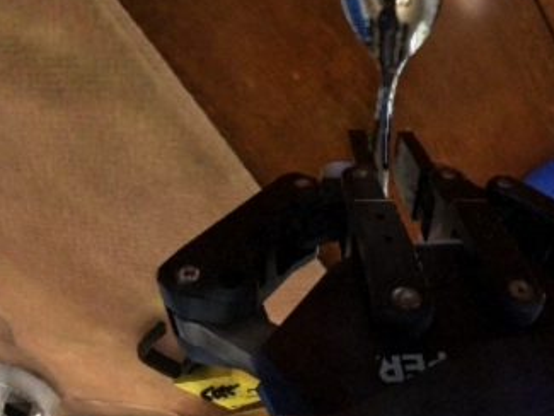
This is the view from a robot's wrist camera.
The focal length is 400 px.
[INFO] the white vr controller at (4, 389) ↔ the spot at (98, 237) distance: 13.5 inches
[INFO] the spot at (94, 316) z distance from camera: 11.8 inches
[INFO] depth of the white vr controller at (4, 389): 15.5 inches
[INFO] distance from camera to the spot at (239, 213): 4.1 inches
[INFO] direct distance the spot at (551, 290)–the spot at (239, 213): 3.2 inches
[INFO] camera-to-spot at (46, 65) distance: 7.2 inches
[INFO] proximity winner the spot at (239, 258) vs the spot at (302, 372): the spot at (302, 372)
